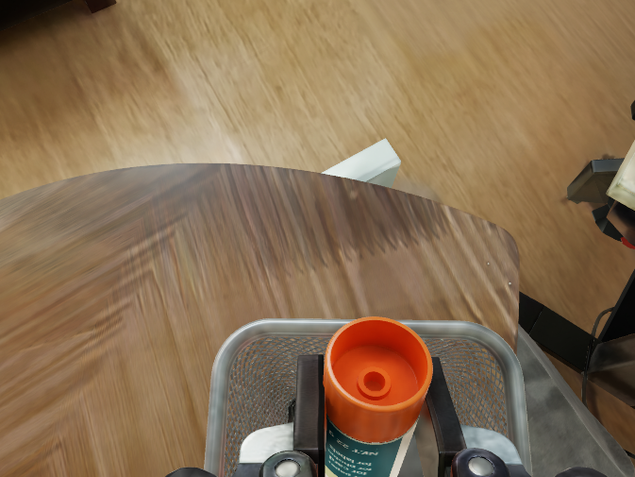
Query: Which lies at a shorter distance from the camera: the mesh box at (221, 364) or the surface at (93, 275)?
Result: The mesh box at (221, 364)
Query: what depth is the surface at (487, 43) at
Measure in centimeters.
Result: Around 155.1 centimeters
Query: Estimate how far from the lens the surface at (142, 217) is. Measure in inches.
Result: Around 13.0 inches
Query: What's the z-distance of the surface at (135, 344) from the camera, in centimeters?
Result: Around 30.8 centimeters
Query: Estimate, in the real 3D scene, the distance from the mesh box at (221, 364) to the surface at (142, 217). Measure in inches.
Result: Around 6.3 inches
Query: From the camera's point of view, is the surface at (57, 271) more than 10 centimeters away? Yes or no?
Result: Yes
